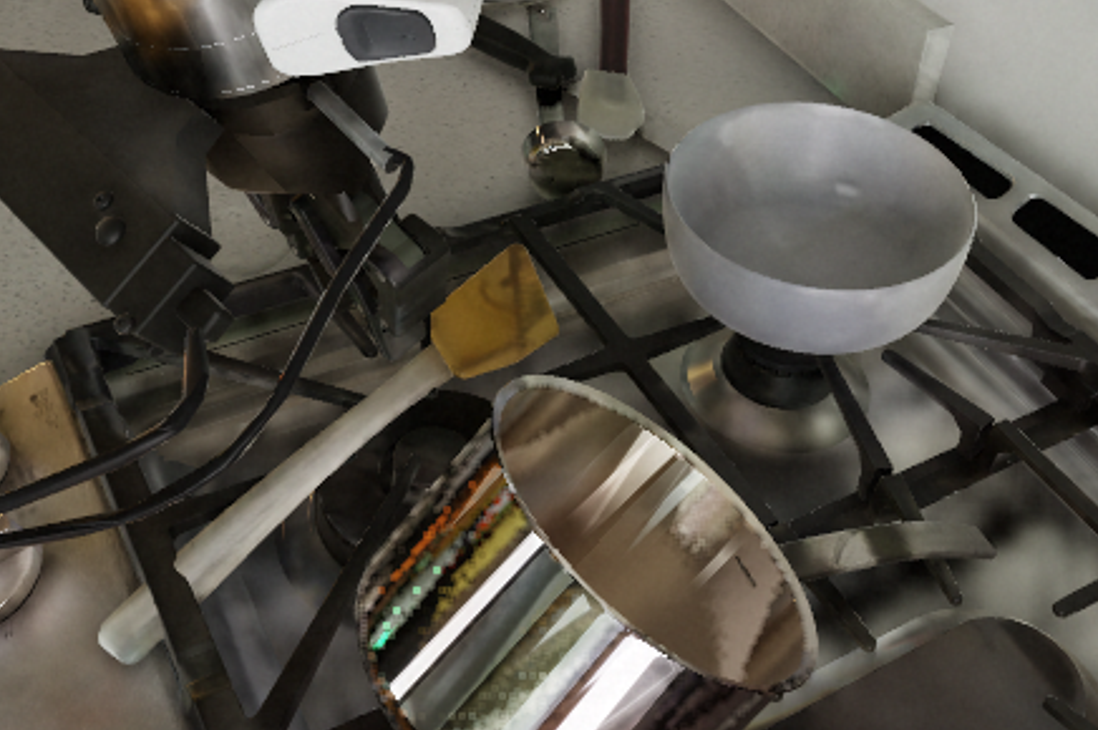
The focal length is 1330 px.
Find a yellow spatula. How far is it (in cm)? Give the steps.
Position in the image: (484, 303)
Edges: (179, 573), (541, 284)
Span in the image = sqrt((541 - 179)^2 + (573 - 284)^2) = 463 px
Real span: about 24.3 cm
Depth = focal length * real span / span in the image = 1330 * 24.3 / 463 = 69.8 cm
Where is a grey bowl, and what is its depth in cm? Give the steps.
Position in the image: (887, 237)
Edges: (664, 229), (974, 229)
Span in the image = 974 - 664 = 310 px
Real span: about 17.8 cm
Depth = focal length * real span / span in the image = 1330 * 17.8 / 310 = 76.4 cm
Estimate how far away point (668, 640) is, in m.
0.59
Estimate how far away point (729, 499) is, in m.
0.59
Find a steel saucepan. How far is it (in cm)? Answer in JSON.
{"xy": [645, 620], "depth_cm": 60.2}
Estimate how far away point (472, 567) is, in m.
0.47
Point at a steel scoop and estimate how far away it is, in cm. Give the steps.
Position in the image: (560, 167)
Edges: (521, 153), (589, 126)
Span in the image = sqrt((589 - 521)^2 + (153 - 126)^2) = 73 px
Real span: about 4.8 cm
Depth = focal length * real span / span in the image = 1330 * 4.8 / 73 = 87.5 cm
